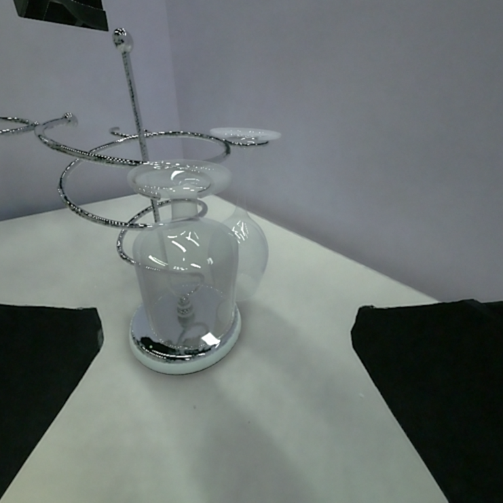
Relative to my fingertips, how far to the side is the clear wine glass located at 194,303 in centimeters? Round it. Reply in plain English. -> About 2 cm to the left, I think.
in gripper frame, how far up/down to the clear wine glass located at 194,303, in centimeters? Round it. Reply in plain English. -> For the arm to point straight at the clear wine glass located at 194,303, its up/down shift in the gripper frame is 4 cm down.
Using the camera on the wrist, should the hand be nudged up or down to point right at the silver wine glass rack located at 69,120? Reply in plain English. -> Nudge it up.
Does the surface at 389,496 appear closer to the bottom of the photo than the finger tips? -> Yes.
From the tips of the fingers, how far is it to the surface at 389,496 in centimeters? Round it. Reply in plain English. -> Distance is 25 cm.
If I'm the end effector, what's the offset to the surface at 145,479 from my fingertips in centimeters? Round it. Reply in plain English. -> Move the gripper 7 cm to the left, 21 cm down and 4 cm forward.
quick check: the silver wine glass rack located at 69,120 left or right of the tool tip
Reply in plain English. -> Hmm, left.
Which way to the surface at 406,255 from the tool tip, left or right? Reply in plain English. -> Confirmed: right.
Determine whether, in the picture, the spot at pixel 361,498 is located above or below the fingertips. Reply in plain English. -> In the picture, the spot at pixel 361,498 is below the fingertips.
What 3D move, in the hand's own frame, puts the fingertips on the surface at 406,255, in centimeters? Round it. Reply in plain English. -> The hand-frame displacement from the fingertips to the surface at 406,255 is 29 cm to the right, 13 cm down and 31 cm forward.
